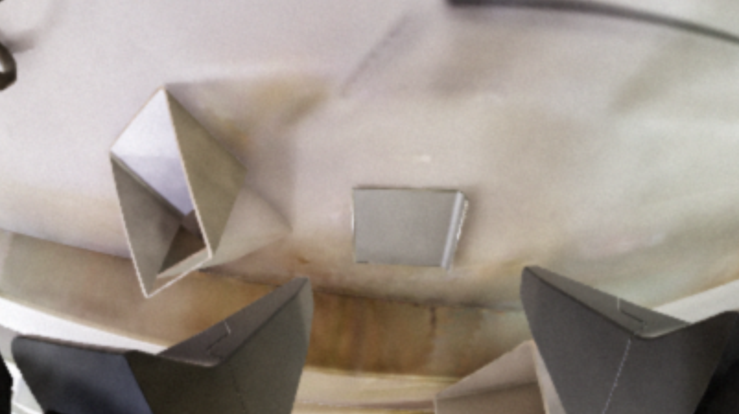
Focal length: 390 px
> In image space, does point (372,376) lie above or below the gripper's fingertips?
below
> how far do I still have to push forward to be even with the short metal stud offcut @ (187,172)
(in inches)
0.5
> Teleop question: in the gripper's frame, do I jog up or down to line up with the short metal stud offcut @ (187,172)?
up
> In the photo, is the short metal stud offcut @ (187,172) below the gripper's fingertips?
no
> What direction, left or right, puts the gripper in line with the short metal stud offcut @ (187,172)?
left
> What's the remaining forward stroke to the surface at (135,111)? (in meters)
0.031
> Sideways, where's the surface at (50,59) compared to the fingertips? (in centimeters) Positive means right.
-13.8
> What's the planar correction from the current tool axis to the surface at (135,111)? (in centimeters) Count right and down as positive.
[-10.4, -5.5]
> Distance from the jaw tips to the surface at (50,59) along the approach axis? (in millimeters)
18
